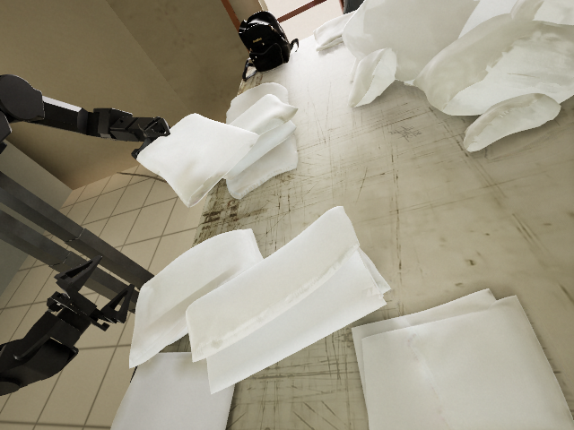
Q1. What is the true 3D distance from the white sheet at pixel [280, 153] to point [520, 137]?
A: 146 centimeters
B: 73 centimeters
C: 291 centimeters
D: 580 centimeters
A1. B

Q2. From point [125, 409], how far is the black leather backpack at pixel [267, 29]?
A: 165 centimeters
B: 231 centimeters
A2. A

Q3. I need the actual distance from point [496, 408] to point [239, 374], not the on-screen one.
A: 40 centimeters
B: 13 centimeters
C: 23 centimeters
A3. A

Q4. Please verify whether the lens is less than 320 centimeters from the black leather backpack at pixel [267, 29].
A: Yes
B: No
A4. A

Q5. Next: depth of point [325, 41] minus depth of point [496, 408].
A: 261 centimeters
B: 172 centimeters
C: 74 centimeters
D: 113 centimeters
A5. D

